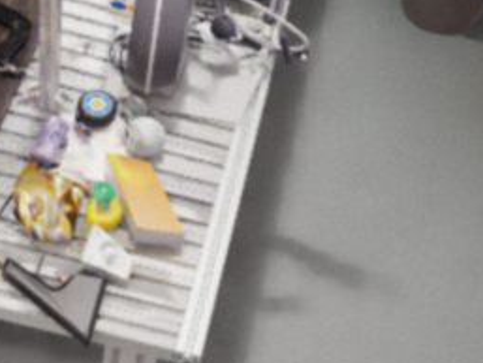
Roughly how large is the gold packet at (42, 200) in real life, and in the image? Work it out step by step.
Actual size ≈ 11.6 cm
Endpoints: (13, 189), (77, 214)
Size in the image = √((77 − 13)² + (214 − 189)²) = 69 px
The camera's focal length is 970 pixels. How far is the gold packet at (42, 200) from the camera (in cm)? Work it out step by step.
Depth = focal length × actual size / size in the image = 970 × 11.6 / 69 = 163.1 cm
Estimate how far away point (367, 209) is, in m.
2.750
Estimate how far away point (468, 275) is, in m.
2.684
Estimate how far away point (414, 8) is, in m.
3.175
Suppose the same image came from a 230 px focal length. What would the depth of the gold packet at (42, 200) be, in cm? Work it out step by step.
Depth = focal length × actual size / size in the image = 230 × 11.6 / 69 = 38.7 cm
